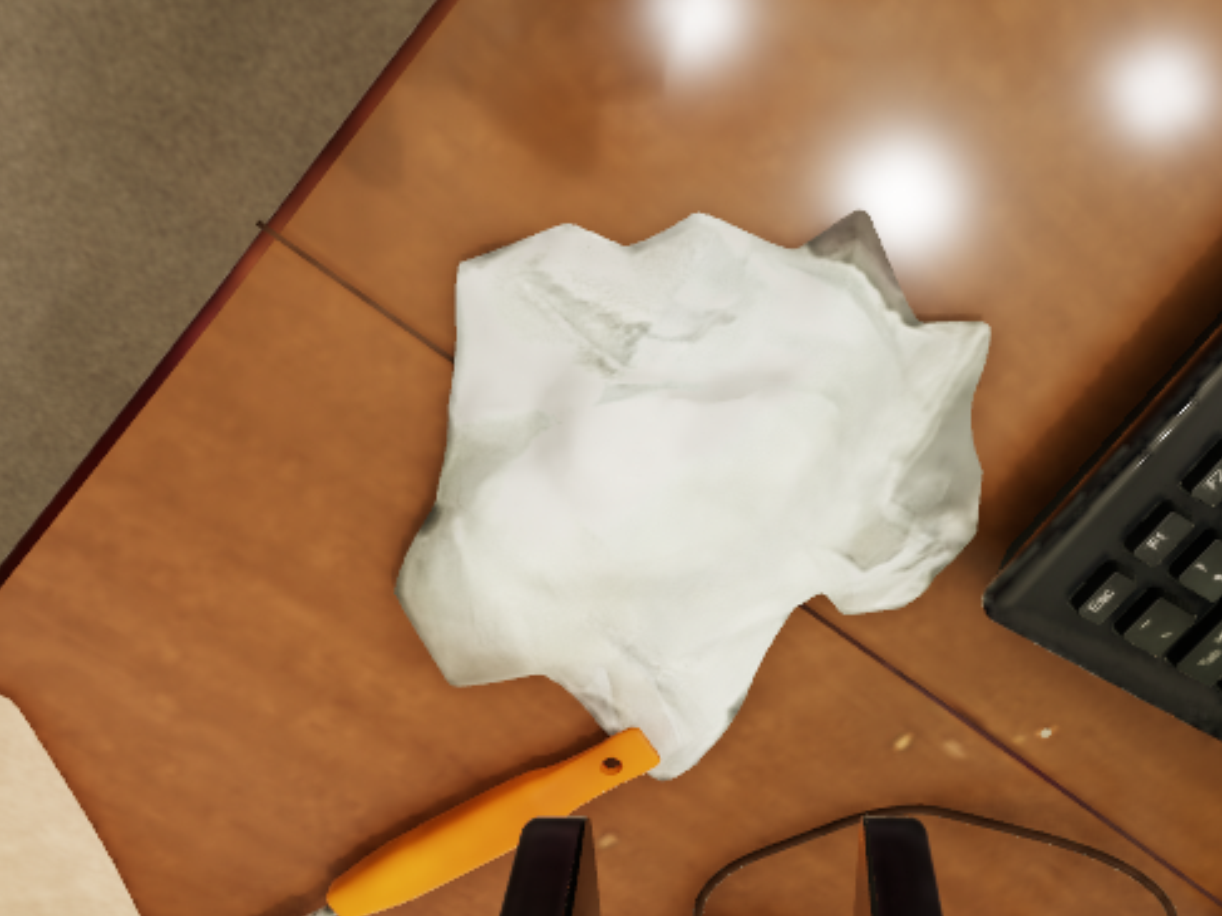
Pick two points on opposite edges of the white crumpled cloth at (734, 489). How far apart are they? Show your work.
True span ≈ 12.9 cm
Opposite edges: (446, 431), (972, 537)
Span in the image = sqrt((972 - 446)^2 + (537 - 431)^2) = 537 px
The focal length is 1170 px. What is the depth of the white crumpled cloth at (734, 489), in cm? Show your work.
Distance = focal length * true span / span in the image = 1170 * 12.9 / 537 = 28.1 cm
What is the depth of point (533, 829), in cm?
12.1
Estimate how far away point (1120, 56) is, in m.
0.242
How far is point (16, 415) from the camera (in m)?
1.087
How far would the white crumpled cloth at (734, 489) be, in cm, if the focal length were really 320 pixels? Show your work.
Distance = focal length * true span / span in the image = 320 * 12.9 / 537 = 7.7 cm
